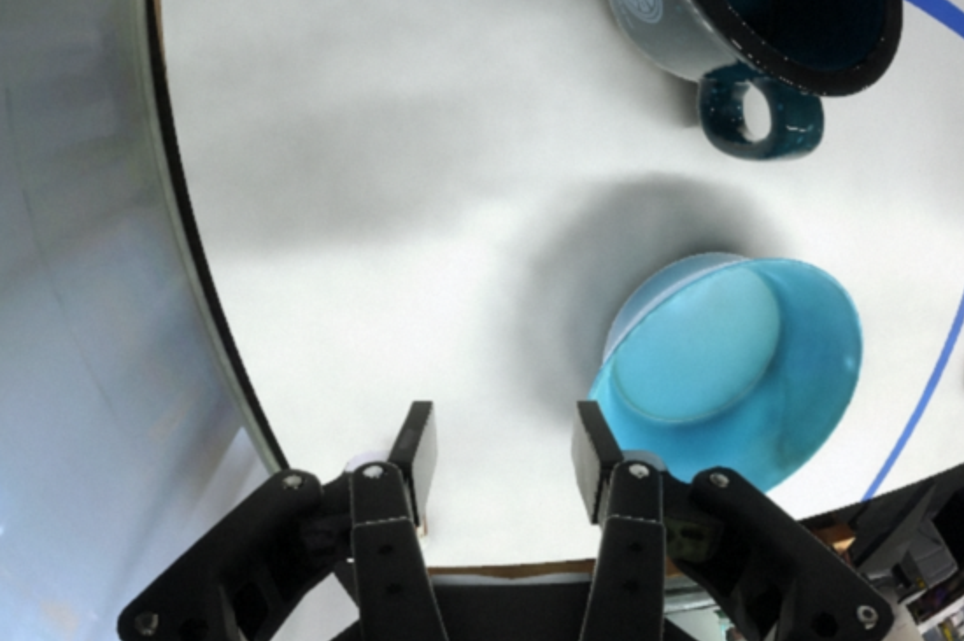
For the fingertips to be even with pixel 339,335, the arm must advance eleven centimetres.
For the fingertips to be even with pixel 922,359, the arm must advance thirteen centimetres.
The lateral offset of pixel 922,359 from the gripper fingertips is forty centimetres right.
